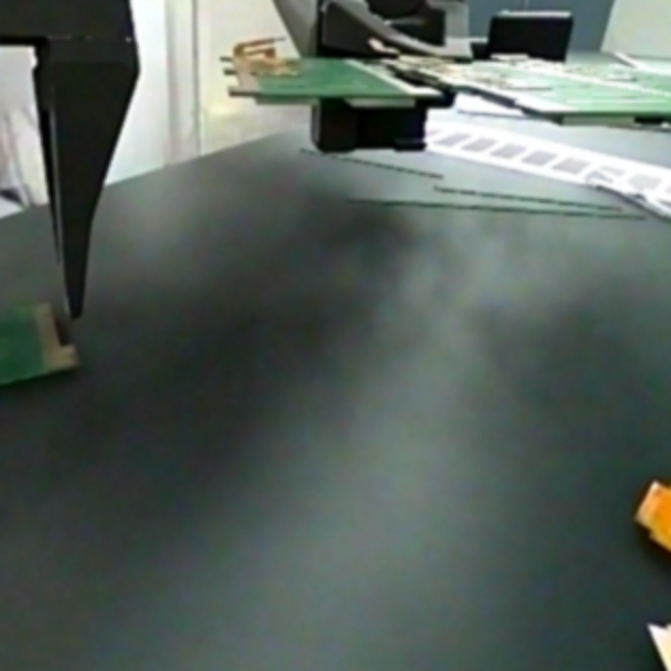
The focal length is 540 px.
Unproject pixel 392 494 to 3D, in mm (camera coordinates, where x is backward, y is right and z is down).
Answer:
(-121, 11, 32)

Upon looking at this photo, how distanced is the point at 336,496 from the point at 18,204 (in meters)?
2.013

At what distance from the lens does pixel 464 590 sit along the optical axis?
4.12 inches

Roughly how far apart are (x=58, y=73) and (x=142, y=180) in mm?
198

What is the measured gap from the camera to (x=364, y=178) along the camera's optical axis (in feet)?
1.113

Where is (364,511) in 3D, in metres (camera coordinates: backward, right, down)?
(-0.116, 0.005, 0.035)

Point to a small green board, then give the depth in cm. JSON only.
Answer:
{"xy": [637, 110], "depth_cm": 10.2}

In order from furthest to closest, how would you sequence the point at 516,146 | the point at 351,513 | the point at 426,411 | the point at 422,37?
the point at 516,146 → the point at 422,37 → the point at 426,411 → the point at 351,513

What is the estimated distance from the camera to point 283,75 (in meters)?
0.147

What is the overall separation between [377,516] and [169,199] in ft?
0.698

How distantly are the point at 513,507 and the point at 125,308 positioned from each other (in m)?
0.127

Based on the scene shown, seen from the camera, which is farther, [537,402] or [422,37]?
[422,37]

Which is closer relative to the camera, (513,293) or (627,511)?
(627,511)

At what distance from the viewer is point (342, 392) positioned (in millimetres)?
149

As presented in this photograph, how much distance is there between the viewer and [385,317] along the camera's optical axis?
0.611ft

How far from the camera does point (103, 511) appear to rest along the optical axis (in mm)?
109

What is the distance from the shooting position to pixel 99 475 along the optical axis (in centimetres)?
11.6

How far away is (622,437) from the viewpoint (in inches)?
5.75
